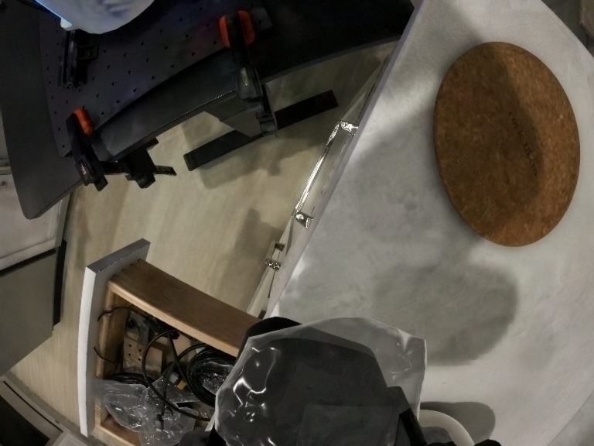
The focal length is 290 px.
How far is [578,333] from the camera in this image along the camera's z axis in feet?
0.783

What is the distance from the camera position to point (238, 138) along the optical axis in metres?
1.031

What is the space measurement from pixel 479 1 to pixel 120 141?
15.84 inches

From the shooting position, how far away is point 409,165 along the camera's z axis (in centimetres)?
20.6

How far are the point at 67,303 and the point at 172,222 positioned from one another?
948 mm

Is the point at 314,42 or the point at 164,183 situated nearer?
the point at 314,42

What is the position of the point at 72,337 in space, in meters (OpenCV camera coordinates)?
(-1.418, 0.725, 1.338)

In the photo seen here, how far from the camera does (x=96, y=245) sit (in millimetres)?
1215

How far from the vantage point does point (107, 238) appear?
1206mm

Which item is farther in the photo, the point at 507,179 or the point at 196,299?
the point at 196,299

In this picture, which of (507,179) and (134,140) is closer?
(507,179)

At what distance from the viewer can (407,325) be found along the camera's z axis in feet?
0.759

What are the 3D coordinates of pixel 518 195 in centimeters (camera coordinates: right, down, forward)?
(19.1, -2.4, 19.8)

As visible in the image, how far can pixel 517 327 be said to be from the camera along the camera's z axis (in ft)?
0.766

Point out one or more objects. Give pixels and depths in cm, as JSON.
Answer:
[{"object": "clear plastic bag", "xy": [109, 392], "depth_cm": 37.1}, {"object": "brown round cork trivet", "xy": [490, 179], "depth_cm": 19.6}]

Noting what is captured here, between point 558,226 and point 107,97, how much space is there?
50.9 centimetres

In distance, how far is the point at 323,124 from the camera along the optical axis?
1103 mm

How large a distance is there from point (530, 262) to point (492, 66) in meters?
0.188
